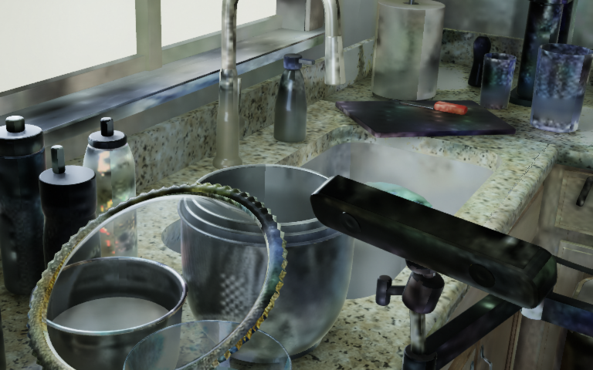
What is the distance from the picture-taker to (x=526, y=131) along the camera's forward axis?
1.906 meters

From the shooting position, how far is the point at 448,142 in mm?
1817

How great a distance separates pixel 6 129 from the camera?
105.7 centimetres

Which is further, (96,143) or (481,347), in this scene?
(481,347)

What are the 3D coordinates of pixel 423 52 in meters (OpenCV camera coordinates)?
(0.315, -0.331, 2.016)

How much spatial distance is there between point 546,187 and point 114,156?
1.112 metres

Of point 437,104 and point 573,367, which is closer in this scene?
point 573,367

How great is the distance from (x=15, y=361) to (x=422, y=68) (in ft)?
4.394

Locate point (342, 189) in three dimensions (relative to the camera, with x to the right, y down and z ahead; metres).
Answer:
(0.037, 0.003, 0.649)

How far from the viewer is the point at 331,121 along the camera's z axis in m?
1.914

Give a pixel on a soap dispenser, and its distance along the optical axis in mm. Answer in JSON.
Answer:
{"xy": [294, 105], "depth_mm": 1727}

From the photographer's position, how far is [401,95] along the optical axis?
2.053m

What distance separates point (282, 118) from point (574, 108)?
69.1 cm

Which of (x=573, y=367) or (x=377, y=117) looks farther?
(x=377, y=117)

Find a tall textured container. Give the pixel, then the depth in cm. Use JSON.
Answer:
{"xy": [554, 77], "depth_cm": 185.9}

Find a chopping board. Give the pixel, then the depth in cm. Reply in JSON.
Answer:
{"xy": [391, 125], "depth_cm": 185.9}

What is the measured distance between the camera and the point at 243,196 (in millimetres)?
933

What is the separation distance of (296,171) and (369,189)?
1.436 ft

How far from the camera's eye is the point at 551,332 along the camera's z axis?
6.403 ft

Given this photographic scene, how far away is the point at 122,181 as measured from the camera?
113.3 centimetres
